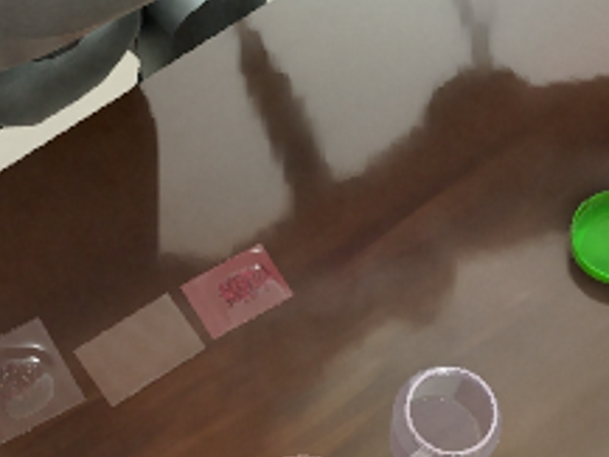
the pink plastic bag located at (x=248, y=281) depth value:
1.49 m
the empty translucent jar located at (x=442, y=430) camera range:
1.47 m
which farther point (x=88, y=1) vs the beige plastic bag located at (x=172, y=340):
The beige plastic bag located at (x=172, y=340)
